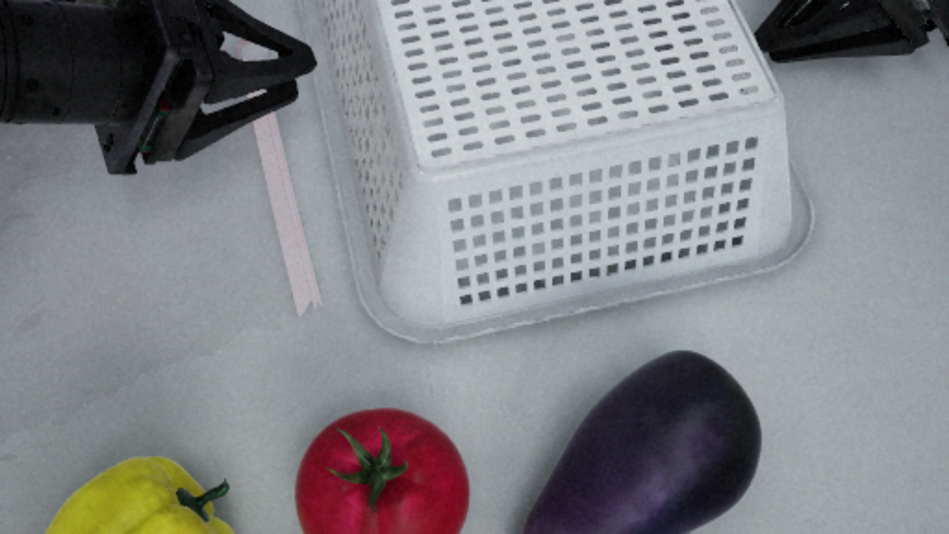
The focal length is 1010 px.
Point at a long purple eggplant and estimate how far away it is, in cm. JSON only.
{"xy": [683, 445], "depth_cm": 44.4}
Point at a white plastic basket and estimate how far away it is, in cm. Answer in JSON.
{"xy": [783, 208], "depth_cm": 55.9}
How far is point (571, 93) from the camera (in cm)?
51.0
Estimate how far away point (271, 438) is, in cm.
52.9
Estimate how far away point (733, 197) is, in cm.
53.8
